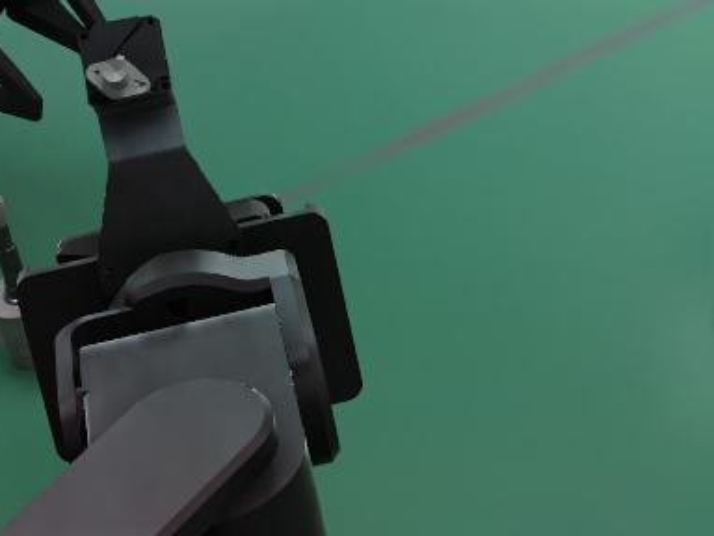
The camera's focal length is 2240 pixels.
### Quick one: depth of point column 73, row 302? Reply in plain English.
That's 71.4 centimeters.

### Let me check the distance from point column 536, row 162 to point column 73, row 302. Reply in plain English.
36.2 centimeters

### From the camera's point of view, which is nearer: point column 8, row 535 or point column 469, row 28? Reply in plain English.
The closer one is point column 8, row 535.

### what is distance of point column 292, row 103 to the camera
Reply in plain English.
About 109.3 centimeters.

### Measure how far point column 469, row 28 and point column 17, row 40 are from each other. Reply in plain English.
It's about 24.0 centimeters.

